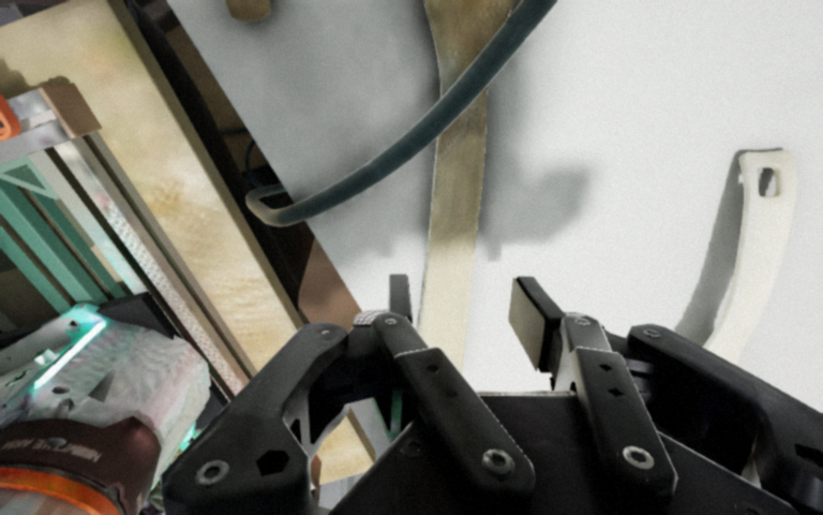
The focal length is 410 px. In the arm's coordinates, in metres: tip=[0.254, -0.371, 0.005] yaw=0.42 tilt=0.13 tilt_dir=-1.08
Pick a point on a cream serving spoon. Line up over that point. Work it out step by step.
Cream serving spoon: at (746, 290)
Spot straight below the gripper: (447, 259)
Offset right in the picture: about 0.144 m
Offset up in the picture: about -0.005 m
Picture right, in the arm's axes = (cos(yaw), sin(yaw)) = (cos(0.42), sin(0.42)) = (0.913, 0.408)
Picture up, in the arm's axes = (-sin(yaw), cos(yaw)) = (-0.408, 0.913)
Move = offset right * picture right + offset up * picture up = 0.144 * (0.913, 0.408) + (-0.005) * (-0.408, 0.913) = (0.134, 0.054) m
Goal = tip + move = (0.254, -0.371) + (0.134, 0.054) = (0.388, -0.317) m
Distance to move = sqrt(0.134^2 + 0.054^2) = 0.144 m
Lined up already (within 0.02 m)? 0.144 >= 0.02, so no
